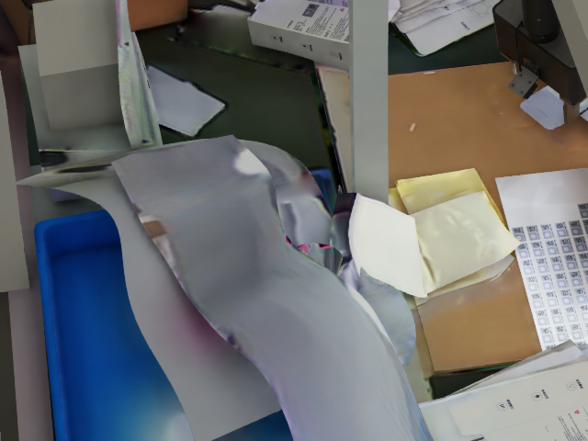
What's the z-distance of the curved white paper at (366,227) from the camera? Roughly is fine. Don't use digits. Two hundred thirty-three centimetres
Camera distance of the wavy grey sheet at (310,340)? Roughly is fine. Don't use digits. Two hundred twelve centimetres
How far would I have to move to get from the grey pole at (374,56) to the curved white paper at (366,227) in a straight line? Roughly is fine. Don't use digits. Twenty-four centimetres
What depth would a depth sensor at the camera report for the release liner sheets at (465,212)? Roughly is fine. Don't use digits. Two hundred forty-one centimetres
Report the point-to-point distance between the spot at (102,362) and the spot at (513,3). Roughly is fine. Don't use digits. Sixty-eight centimetres
